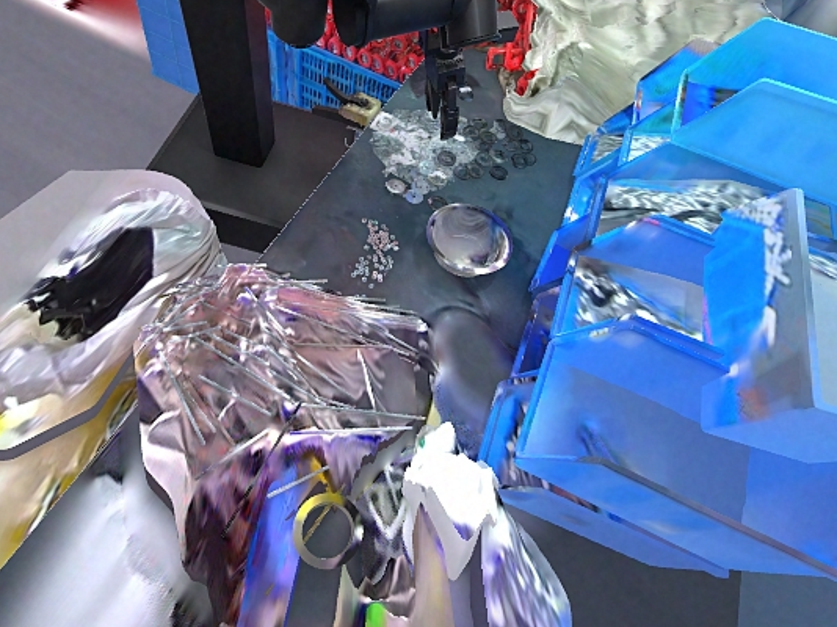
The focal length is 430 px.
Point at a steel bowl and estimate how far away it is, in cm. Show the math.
Pixel: (485, 245)
Endpoints: (428, 240), (512, 240)
Apparent size = 512 - 428 = 84 px
Real size ~ 18.4 cm
Distance = focal length * real size / apparent size = 430 * 18.4 / 84 = 94.2 cm
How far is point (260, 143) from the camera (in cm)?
133.5
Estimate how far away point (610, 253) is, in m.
0.722
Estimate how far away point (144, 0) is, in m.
1.667
